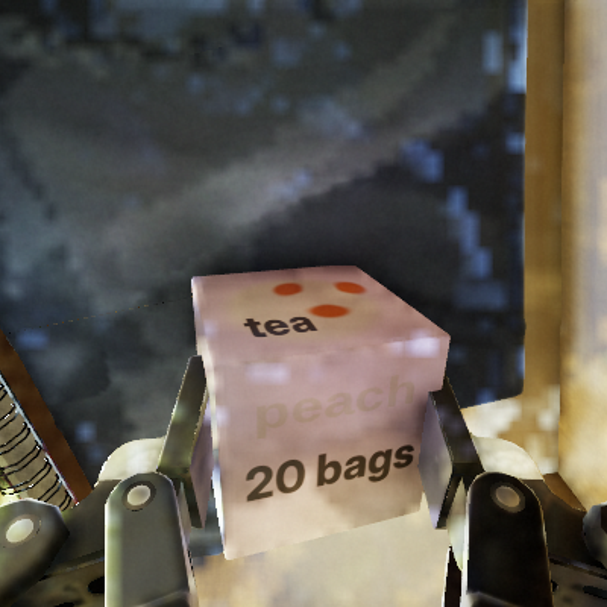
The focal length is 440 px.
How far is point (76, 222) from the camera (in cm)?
13.9
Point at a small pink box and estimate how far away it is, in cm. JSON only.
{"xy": [298, 339], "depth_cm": 9.6}
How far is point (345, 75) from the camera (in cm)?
12.2
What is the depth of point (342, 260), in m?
0.144
